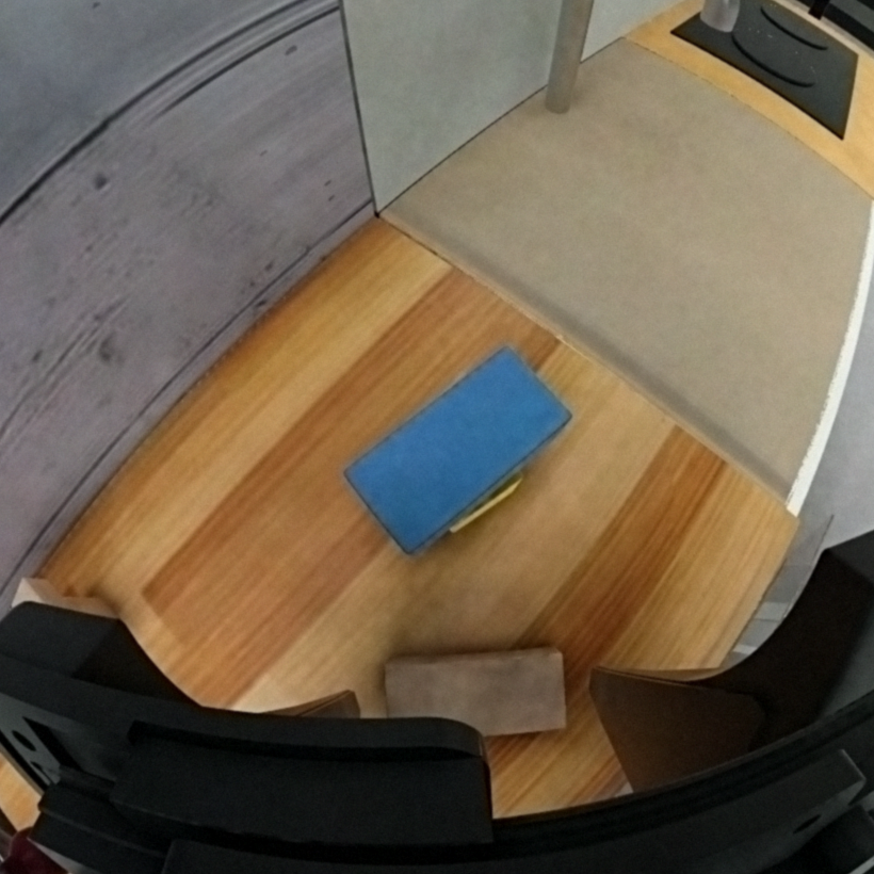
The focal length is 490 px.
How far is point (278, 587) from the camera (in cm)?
15.8
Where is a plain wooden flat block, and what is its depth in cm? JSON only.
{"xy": [485, 690], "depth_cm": 13.5}
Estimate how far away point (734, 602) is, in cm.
15.7
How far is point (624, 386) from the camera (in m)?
0.19
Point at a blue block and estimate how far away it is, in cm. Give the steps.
Position in the image: (491, 413)
Opposite edges: (375, 516), (543, 382)
Size in pixels = sqrt((543 - 375)**2 + (516 - 382)**2) = 215 px
True size ~ 5.7 cm
Depth = focal length * true size / size in pixels = 490 * 5.7 / 215 = 13.0 cm
